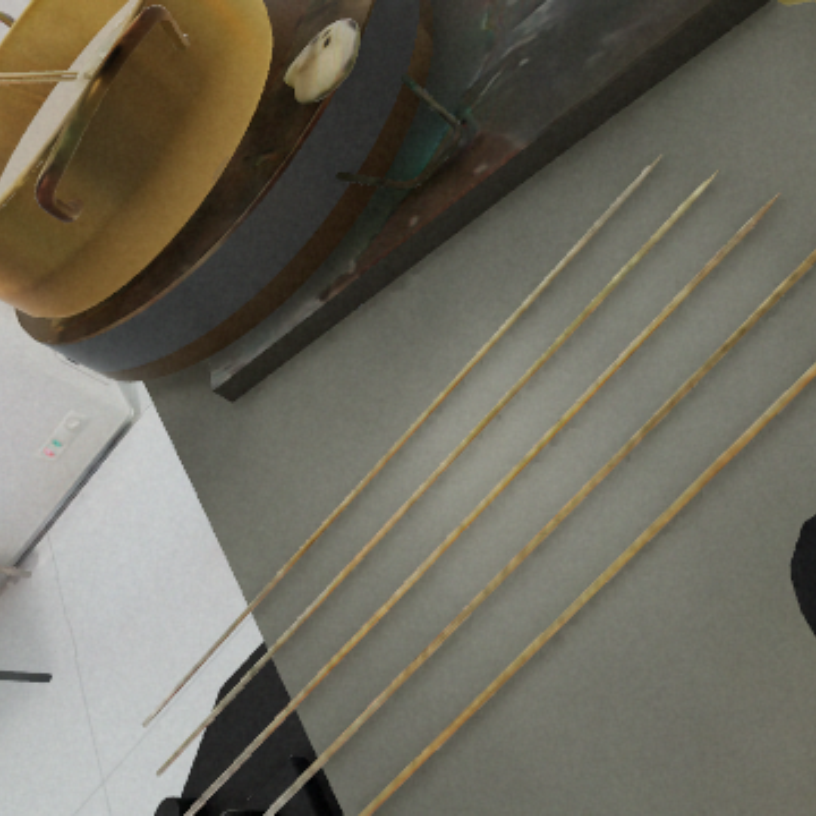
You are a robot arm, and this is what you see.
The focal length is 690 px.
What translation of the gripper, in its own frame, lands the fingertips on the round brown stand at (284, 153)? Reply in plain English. You'd move 2 cm left, 1 cm up and 34 cm forward.
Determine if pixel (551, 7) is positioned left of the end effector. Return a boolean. false
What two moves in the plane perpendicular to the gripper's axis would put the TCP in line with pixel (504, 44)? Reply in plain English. Translate 11 cm right and 7 cm up.
